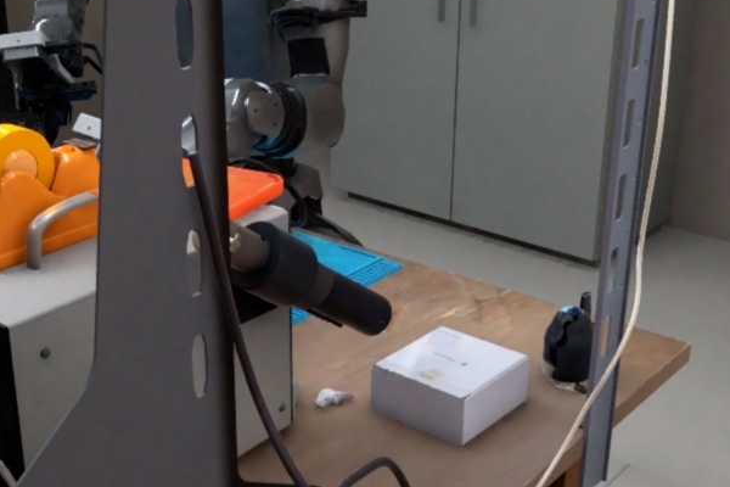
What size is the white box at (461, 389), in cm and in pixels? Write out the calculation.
Real span ~ 10.6 cm
Edges: (380, 361), (514, 408)
Span in the image = sqrt((514 - 380)**2 + (408 - 361)**2) = 142 px
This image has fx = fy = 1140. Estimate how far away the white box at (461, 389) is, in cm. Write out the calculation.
Depth = focal length * real span / span in the image = 1140 * 10.6 / 142 = 85.1 cm
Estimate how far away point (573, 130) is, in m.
2.864
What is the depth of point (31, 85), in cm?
124.6
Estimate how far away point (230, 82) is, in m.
0.983
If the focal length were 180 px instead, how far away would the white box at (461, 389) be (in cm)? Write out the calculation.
Depth = focal length * real span / span in the image = 180 * 10.6 / 142 = 13.4 cm
